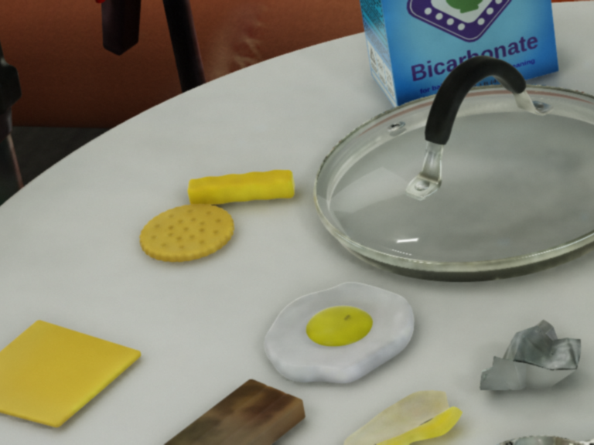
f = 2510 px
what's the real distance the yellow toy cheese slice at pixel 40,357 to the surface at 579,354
10.1 inches

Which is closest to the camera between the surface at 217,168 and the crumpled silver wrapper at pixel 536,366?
The crumpled silver wrapper at pixel 536,366

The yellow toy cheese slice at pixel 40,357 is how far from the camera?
45.9 inches

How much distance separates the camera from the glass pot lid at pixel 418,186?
47.1 inches

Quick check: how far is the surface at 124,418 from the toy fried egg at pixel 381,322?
4.9 inches

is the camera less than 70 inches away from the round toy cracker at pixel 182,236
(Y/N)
Y

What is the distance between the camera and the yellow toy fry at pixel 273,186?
49.4 inches

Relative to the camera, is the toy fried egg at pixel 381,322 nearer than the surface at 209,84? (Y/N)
Y

